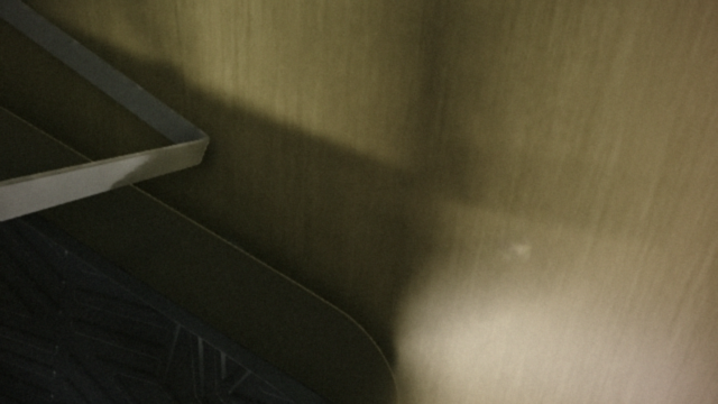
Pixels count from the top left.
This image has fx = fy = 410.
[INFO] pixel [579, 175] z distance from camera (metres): 0.13
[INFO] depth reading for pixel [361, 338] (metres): 0.15
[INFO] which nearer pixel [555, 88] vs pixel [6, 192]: pixel [6, 192]
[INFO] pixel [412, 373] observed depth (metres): 0.18
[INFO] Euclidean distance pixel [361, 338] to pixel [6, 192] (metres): 0.12
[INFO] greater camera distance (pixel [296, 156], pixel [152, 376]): pixel [152, 376]
